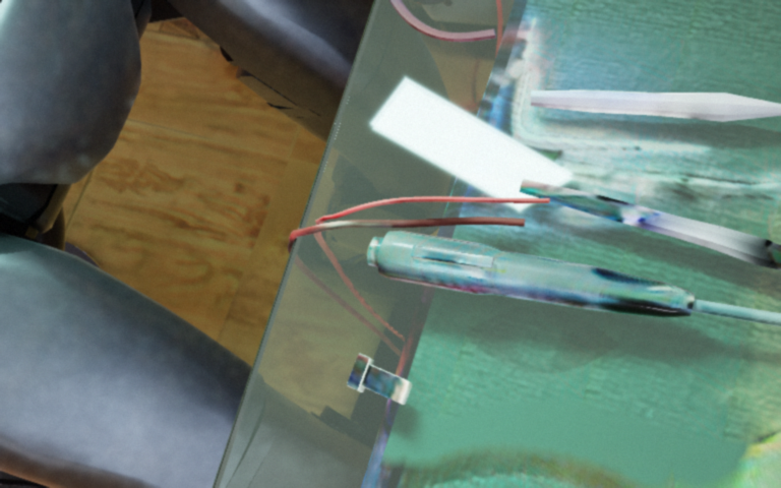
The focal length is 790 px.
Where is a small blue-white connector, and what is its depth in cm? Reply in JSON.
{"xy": [398, 385], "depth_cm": 27.7}
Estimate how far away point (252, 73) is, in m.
0.462
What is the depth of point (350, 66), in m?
0.455
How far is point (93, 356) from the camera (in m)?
0.338
